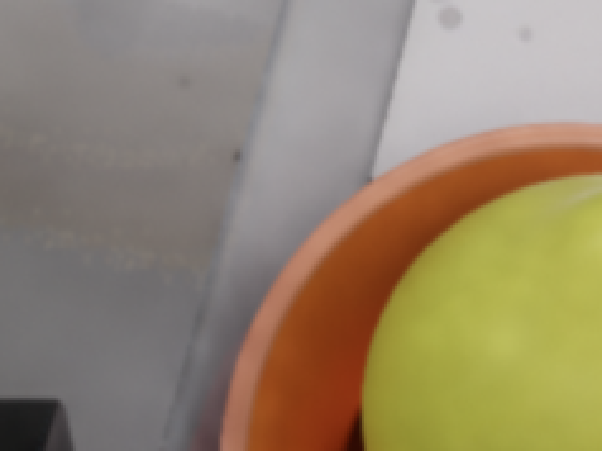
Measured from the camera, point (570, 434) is 10.0 cm away.
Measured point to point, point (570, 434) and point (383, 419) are 1.8 cm apart.
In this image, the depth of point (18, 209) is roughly 23.3 cm.
